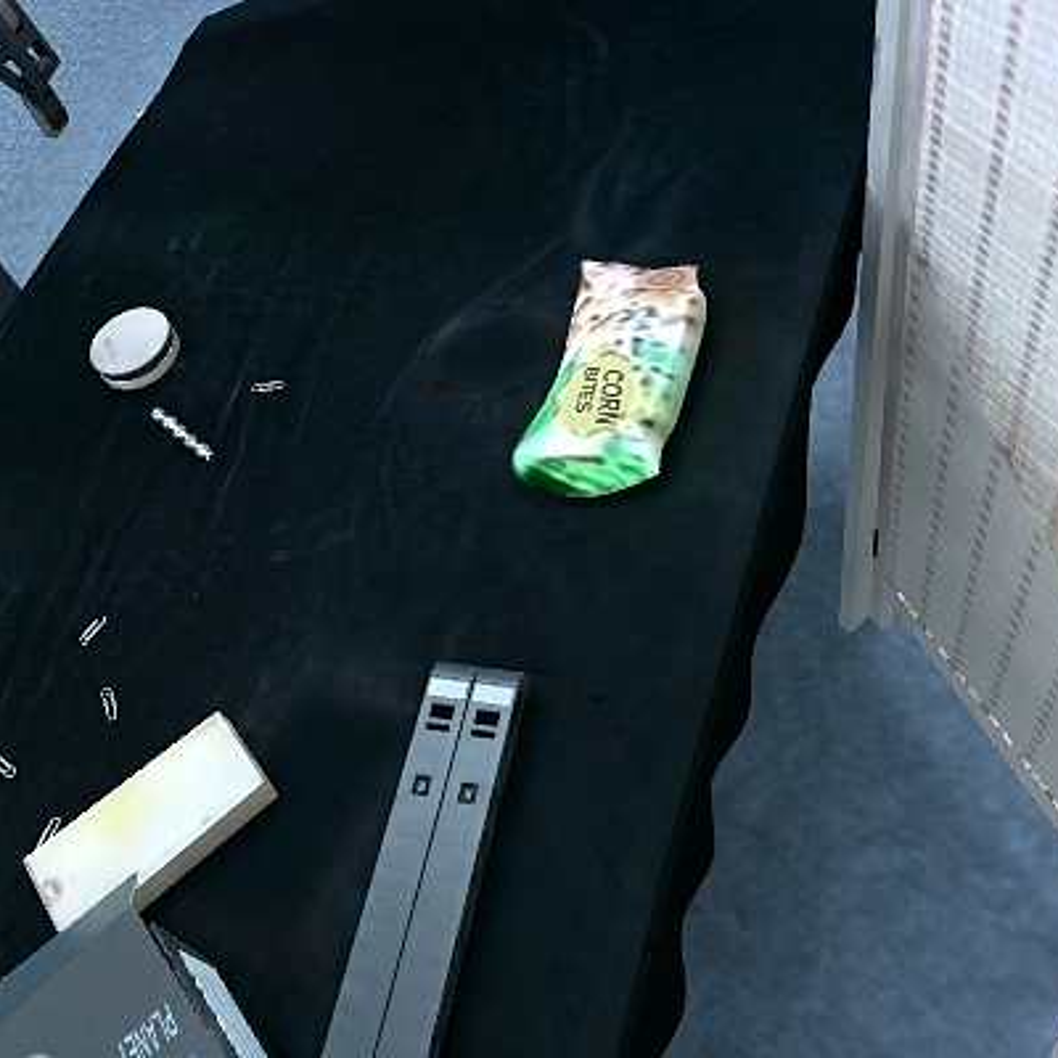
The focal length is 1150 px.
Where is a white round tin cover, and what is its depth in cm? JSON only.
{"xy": [128, 329], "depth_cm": 99.0}
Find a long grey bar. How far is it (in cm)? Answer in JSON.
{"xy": [440, 879], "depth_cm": 65.2}
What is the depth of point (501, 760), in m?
0.682
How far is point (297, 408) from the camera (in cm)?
91.6
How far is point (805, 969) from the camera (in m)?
1.233
